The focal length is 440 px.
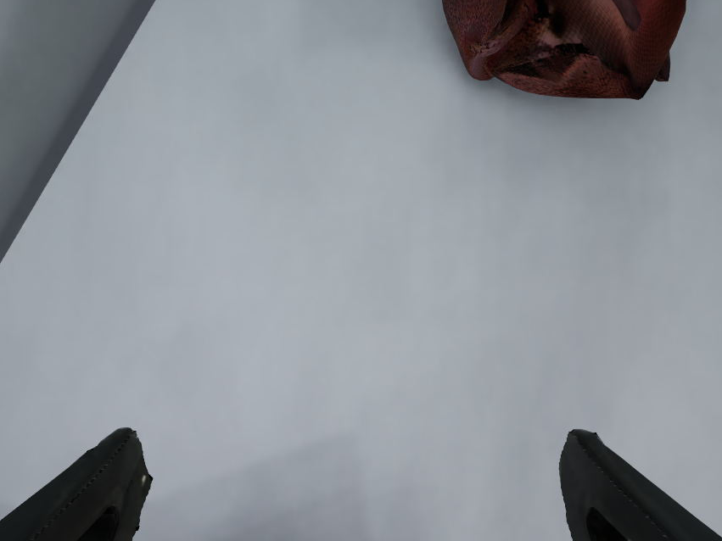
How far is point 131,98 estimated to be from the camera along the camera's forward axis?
286 millimetres

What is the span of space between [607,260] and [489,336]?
86 mm

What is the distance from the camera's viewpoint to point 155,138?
0.29 meters

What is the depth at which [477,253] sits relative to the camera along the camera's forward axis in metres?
0.28

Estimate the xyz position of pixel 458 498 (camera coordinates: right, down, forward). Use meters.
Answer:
(0.061, 0.143, 0.280)

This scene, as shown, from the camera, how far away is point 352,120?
11.04 inches

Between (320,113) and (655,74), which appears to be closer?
(655,74)

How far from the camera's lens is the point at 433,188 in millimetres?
279

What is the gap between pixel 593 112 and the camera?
27.4 cm

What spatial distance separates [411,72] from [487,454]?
9.66 inches

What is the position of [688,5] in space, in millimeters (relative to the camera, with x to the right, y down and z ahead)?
(200, -162, 271)

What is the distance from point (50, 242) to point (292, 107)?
0.18 m

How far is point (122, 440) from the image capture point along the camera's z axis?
0.09m

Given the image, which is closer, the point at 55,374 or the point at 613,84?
the point at 613,84

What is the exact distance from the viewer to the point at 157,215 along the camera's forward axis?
0.29 meters

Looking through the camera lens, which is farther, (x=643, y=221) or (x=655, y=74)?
(x=643, y=221)

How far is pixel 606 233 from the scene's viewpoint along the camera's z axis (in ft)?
0.90

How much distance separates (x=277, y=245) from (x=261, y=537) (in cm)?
18.8

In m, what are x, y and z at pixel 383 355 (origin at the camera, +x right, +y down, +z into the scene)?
(0.014, 0.054, 0.281)

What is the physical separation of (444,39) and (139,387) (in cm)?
29.9

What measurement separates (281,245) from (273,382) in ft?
0.29
